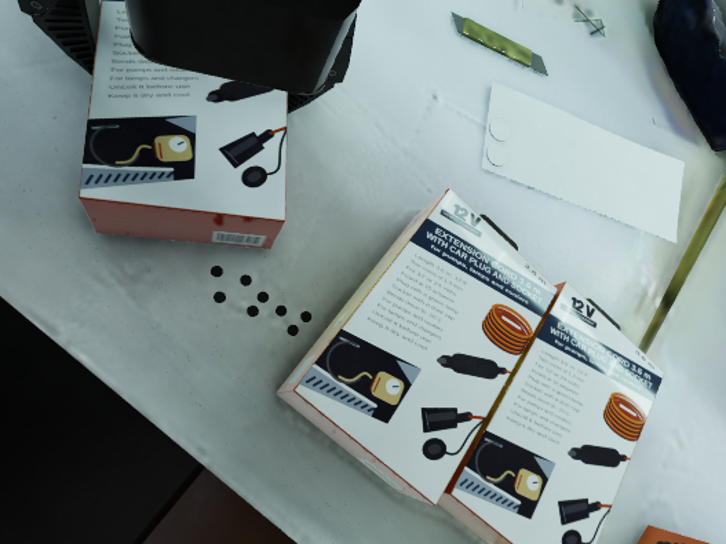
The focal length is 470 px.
**Tell me how far into the scene the surface at 181,269 sits, measured from the camera. No need to be exact.**
11 inches

**delta depth the white sheet at 580,178 vs the product box at 553,442? No need to be exact.**
6 inches

**Identify the one closer to the camera: the olive green cutter blade at 486,37 or the surface at 404,397.**
the surface at 404,397

**Depth reading at the surface at 609,441? No need to be exact.**
12 inches

**Need to know how much deeper the surface at 529,504 is than the surface at 188,65. No need to be exact.**
6 inches

